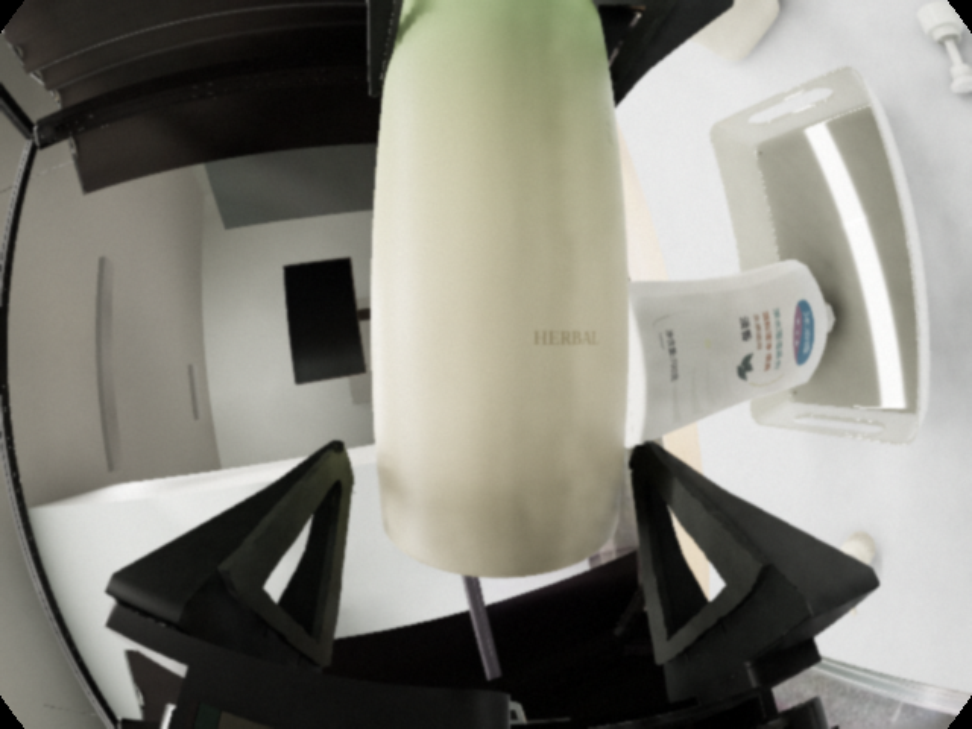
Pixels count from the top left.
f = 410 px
Q1. How far is the translucent plastic basket near (x=792, y=196) beyond where the jaws currently end, along the gripper axis? Measure in mm.
A1. 224 mm

Q2. What distance separates the spot at pixel (x=801, y=334) from the camera? Measure in mm.
A2. 231 mm

Q3. need to line the fingers up with the translucent plastic basket near (x=792, y=196), which way, left or right?
A3. right

